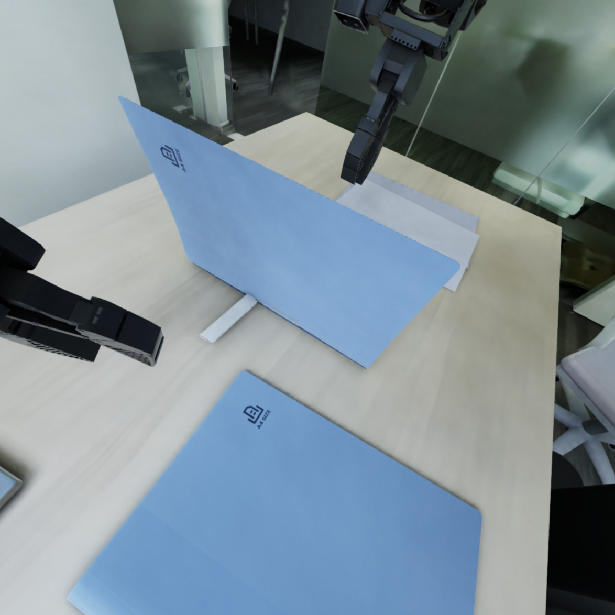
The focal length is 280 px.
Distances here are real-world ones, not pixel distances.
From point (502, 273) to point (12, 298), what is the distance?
695 mm

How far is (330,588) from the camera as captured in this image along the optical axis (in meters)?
0.242

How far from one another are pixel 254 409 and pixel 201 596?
154 mm

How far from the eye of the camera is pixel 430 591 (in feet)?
0.829

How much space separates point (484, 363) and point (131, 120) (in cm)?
52.5

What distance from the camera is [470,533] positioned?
0.285 meters

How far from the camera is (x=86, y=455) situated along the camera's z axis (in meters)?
0.273

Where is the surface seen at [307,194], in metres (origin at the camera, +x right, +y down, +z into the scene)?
(0.000, -0.083, 0.206)

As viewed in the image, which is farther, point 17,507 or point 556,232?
point 556,232

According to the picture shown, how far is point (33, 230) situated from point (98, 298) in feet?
1.236

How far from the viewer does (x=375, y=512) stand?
0.926ft

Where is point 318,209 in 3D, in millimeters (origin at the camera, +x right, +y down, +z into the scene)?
(9, -73, 212)

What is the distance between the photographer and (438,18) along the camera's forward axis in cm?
37.8

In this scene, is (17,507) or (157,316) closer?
(17,507)

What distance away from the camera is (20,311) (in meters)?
0.174

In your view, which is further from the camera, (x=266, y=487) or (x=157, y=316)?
(x=157, y=316)

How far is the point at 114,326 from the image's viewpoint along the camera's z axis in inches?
7.96
